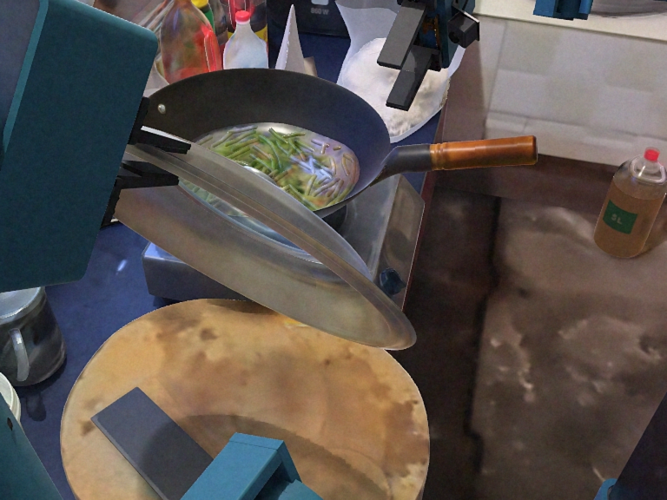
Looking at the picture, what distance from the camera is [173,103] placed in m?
1.112

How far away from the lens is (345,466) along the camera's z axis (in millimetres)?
841

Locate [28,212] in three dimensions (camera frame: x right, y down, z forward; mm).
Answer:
(-141, -17, 341)

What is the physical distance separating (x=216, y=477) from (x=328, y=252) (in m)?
0.153

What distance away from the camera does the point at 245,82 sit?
3.811 ft

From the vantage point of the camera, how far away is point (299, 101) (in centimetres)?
116.5

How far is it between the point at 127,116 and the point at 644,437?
61.7 centimetres

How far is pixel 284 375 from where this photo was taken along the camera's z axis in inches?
36.73

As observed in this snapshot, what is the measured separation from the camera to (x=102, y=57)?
34.4cm

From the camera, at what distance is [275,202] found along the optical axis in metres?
0.476

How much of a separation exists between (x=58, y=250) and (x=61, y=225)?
0.57 inches

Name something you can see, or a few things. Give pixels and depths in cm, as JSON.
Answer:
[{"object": "black wok", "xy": [194, 101], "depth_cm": 113.5}, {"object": "cleaver", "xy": [153, 452], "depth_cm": 84.3}, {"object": "large oil bottle", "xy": [637, 192], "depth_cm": 215.8}, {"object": "silver steel wok lid", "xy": [189, 224], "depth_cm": 71.1}]

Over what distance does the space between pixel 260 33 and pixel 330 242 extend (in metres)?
1.141

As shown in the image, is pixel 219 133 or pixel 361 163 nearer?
pixel 361 163

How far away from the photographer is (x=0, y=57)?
0.311 metres

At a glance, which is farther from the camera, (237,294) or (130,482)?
(237,294)

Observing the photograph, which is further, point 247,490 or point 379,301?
point 379,301

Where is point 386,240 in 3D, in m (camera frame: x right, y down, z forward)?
(0.079, -0.014, 1.092)
